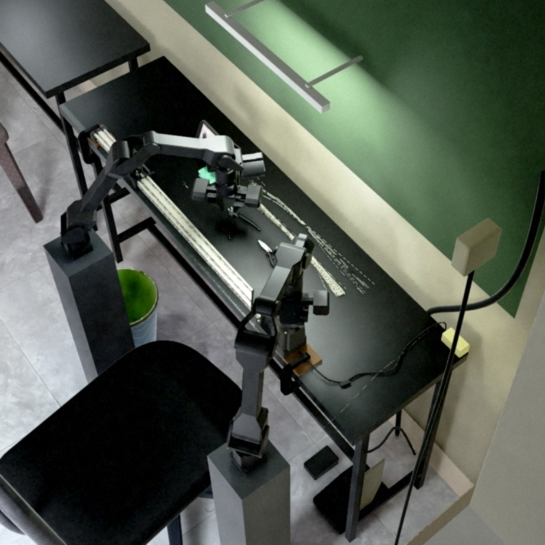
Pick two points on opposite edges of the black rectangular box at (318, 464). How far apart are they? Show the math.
Actual span: about 10.4 cm
Endpoints: (308, 473), (334, 453)
Apparent span = sqrt((334 - 308)^2 + (473 - 453)^2) = 33 px
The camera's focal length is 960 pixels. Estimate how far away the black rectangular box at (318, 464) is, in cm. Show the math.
Depth = focal length * actual span / apparent span = 960 * 10.4 / 33 = 302.5 cm
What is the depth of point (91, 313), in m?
2.746
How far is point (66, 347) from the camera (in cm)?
337.0
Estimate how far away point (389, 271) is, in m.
2.675
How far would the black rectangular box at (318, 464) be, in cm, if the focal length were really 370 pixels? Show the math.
Depth = focal length * actual span / apparent span = 370 * 10.4 / 33 = 116.6 cm
